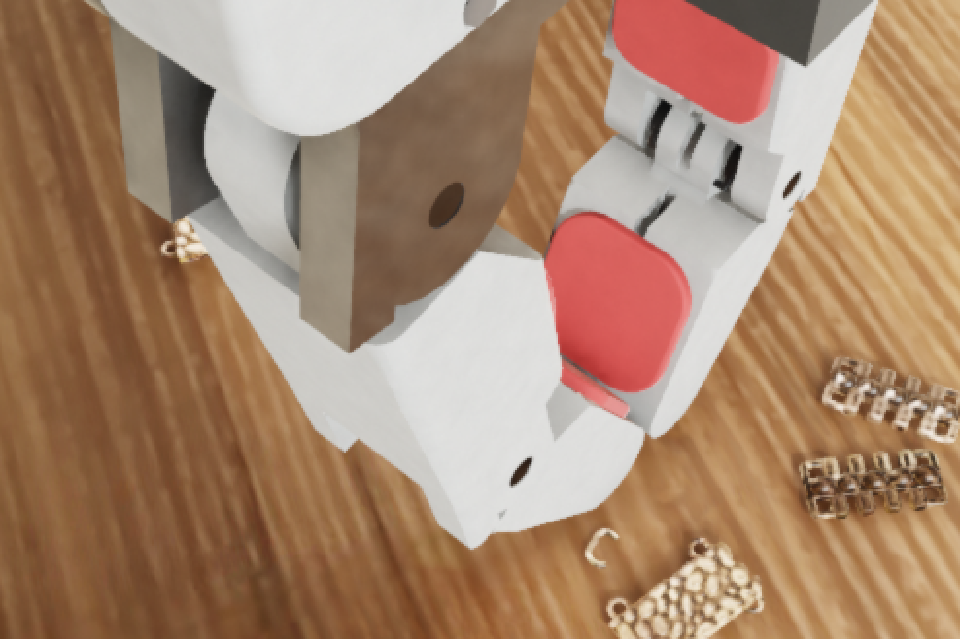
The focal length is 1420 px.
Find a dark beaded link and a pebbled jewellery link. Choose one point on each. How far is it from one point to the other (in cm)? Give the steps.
Dark beaded link: at (922, 480), depth ≈ 28.4 cm
Pebbled jewellery link: at (669, 616), depth ≈ 26.9 cm
Offset in the image plane ≈ 5.7 cm
Depth offset = 28.4 - 26.9 = 1.5 cm
Total distance = √(offset in the image plane² + depth offset²) = √(5.7² + 1.5²) = 5.9 cm
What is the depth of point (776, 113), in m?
0.233
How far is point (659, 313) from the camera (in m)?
0.263
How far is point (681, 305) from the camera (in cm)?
26.0
